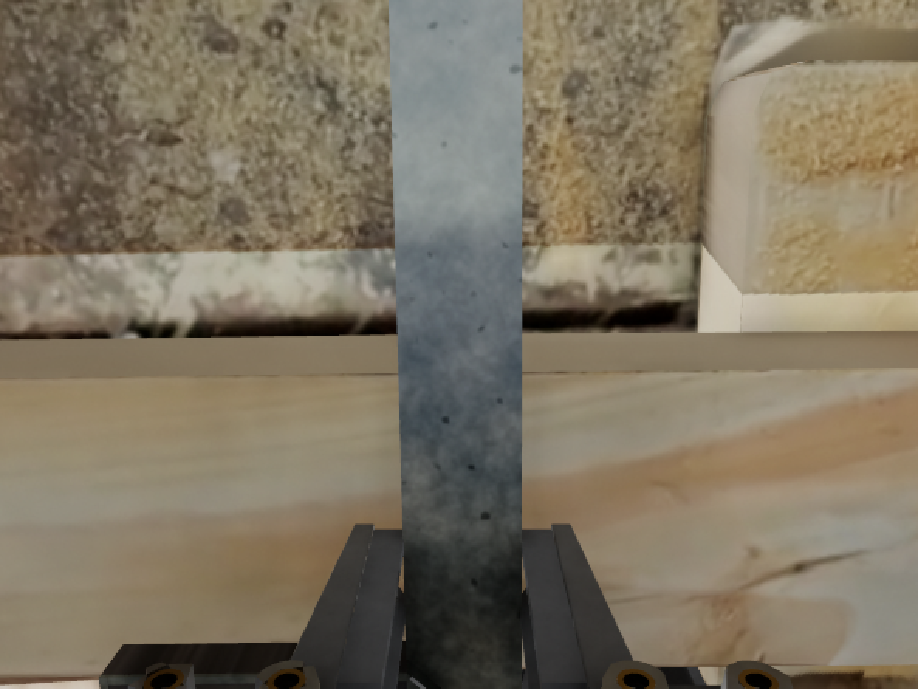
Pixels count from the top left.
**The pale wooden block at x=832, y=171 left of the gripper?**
No

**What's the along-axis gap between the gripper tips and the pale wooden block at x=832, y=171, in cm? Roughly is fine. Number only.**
10

